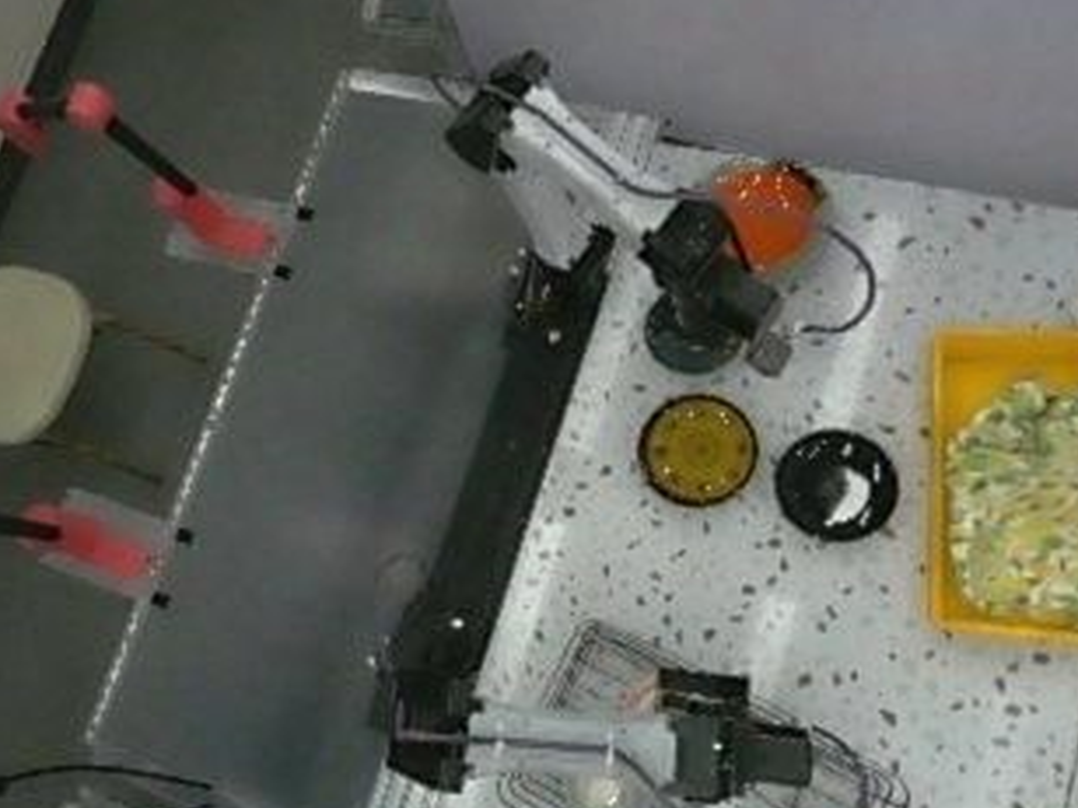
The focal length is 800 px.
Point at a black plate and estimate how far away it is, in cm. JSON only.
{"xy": [824, 470], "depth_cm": 105.4}
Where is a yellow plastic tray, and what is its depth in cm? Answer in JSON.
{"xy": [978, 351], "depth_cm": 102.5}
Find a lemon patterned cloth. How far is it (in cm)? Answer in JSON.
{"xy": [1051, 473], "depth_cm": 91.8}
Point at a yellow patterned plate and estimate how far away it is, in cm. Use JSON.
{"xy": [684, 445], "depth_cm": 109.6}
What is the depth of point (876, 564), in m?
1.020
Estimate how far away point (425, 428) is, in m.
1.200
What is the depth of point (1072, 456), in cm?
92.5
